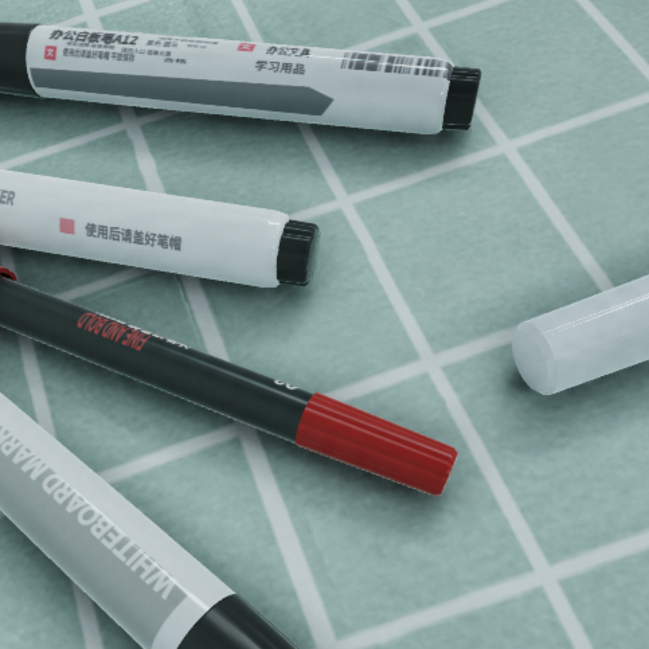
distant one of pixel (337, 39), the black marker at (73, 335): Pixel (337, 39).
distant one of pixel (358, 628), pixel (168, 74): Pixel (168, 74).
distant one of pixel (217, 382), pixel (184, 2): Pixel (184, 2).
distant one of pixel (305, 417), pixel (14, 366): Pixel (14, 366).
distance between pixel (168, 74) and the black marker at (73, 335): 2.9 inches.
